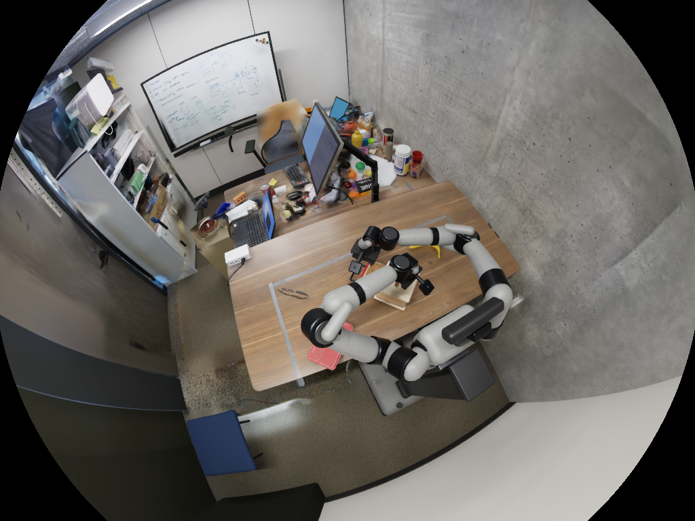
Which has the larger distance to the camera, the white wipes canister at (400, 156) or the surface at (311, 280)?
Answer: The white wipes canister at (400, 156)
Estimate depth: the grey keyboard at (302, 179).
Answer: 1.68 m
Tell me: the surface at (151, 344) or the white box at (244, 254), which is nearer the camera?
Answer: The white box at (244, 254)
Give me the range from the camera to the surface at (208, 297).
Answer: 2.07 m
Which has more distance from the camera: the surface at (201, 427) or the surface at (552, 136)?
Answer: The surface at (201, 427)
